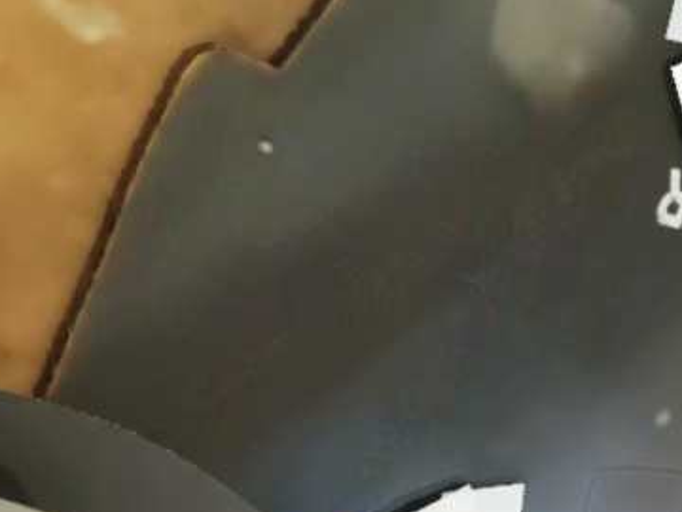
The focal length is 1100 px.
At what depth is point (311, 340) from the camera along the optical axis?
0.740 feet

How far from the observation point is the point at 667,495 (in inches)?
11.02

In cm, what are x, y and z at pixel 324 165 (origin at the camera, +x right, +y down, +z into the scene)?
(-0.3, -1.8, 21.8)

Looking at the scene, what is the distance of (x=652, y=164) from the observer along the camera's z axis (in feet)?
0.835

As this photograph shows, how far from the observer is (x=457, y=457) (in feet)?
0.816

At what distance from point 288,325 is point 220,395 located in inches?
0.77

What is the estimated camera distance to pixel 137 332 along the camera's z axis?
209 mm

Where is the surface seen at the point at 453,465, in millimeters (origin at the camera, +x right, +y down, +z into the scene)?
(25, 47, 249)

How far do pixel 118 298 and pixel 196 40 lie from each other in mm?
51

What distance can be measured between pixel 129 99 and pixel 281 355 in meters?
0.060

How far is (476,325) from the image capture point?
24.3 centimetres

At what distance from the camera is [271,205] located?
0.706 ft

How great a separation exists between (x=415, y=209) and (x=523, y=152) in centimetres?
2.8

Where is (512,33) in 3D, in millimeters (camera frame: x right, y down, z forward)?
(35, -46, 231)

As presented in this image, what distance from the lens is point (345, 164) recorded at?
22.0 centimetres

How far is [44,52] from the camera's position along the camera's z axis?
7.60 inches

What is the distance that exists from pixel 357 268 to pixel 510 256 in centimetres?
3.7

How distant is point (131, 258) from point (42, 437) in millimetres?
126
